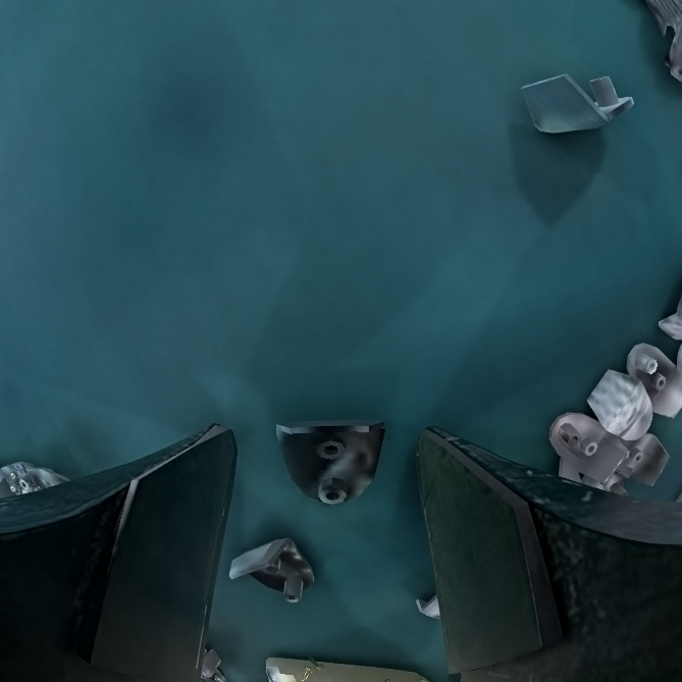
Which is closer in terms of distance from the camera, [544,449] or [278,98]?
[278,98]

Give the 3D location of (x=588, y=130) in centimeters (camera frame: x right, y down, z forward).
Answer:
(7.1, -6.1, 8.6)

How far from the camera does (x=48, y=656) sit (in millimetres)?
24

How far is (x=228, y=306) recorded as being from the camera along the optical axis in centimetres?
9.9

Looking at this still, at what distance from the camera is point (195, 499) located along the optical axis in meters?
0.071

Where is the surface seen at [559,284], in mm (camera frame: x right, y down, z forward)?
(61, -16, 98)

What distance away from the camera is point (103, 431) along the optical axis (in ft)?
0.356

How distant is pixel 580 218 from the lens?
0.092 meters

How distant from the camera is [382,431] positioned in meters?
0.105

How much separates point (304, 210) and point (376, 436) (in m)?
0.063

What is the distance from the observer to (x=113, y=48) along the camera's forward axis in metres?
0.078

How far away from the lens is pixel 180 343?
101mm

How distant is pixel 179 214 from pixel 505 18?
0.350 feet

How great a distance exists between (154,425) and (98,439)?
0.025 metres

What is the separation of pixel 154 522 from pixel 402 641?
0.148 m

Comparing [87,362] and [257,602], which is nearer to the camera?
[87,362]

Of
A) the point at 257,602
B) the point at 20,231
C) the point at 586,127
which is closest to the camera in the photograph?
the point at 586,127

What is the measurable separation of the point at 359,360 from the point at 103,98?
0.347ft

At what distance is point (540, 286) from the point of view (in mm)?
98

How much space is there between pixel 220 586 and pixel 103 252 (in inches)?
5.02

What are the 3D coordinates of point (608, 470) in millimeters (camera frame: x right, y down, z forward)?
(87, 41, 101)

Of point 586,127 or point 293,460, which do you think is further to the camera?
point 293,460

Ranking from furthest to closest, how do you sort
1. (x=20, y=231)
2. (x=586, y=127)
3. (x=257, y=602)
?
(x=257, y=602) > (x=20, y=231) > (x=586, y=127)
